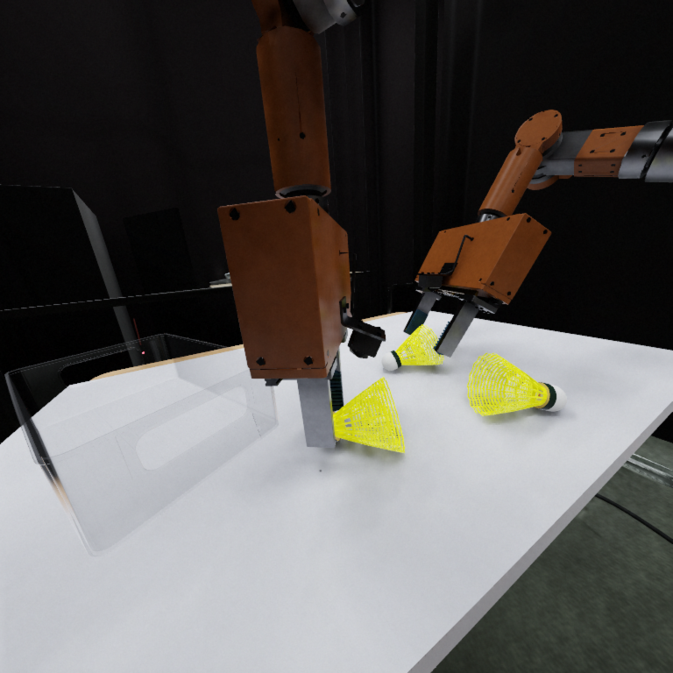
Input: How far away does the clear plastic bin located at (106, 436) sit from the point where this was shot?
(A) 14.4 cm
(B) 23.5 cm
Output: (A) 14.4 cm
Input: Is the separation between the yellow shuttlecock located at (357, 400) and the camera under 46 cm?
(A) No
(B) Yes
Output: (B) Yes
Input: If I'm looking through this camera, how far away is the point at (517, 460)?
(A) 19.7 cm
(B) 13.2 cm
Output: (A) 19.7 cm
